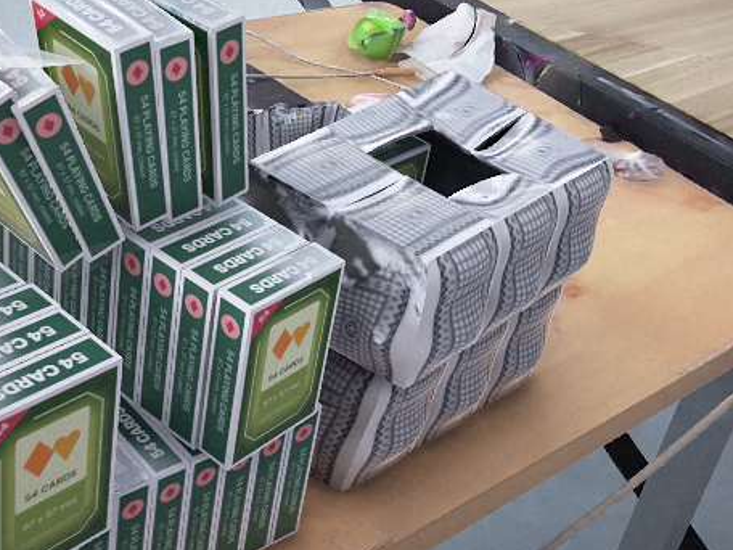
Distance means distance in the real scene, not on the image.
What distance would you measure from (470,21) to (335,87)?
0.664 ft

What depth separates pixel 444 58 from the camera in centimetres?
114.2

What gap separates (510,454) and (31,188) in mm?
359

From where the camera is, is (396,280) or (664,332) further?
(664,332)

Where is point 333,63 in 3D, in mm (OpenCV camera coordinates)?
(-31, -202, 1123)

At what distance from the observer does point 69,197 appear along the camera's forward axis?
465 millimetres

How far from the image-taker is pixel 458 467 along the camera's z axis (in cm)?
68.5

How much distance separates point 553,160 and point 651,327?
23.5 cm

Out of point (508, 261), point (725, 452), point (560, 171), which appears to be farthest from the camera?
point (725, 452)

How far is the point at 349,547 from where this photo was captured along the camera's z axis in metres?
0.62

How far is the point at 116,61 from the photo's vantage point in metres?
0.45

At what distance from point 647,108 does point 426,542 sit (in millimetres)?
598

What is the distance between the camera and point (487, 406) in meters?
0.74

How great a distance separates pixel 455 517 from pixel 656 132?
0.55 meters

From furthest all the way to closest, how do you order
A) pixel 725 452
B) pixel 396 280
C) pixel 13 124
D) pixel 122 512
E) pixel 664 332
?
pixel 725 452 > pixel 664 332 > pixel 396 280 > pixel 122 512 > pixel 13 124

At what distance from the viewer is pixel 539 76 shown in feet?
3.85

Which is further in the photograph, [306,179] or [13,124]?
[306,179]

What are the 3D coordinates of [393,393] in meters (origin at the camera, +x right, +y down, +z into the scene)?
(0.014, 0.062, 0.610)

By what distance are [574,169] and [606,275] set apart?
0.25 m

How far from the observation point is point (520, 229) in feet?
1.98

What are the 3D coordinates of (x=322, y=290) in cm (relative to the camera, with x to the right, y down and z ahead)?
(-1.9, 0.7, 51.2)

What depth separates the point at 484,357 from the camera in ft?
2.22

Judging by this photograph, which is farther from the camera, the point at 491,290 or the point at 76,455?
the point at 491,290
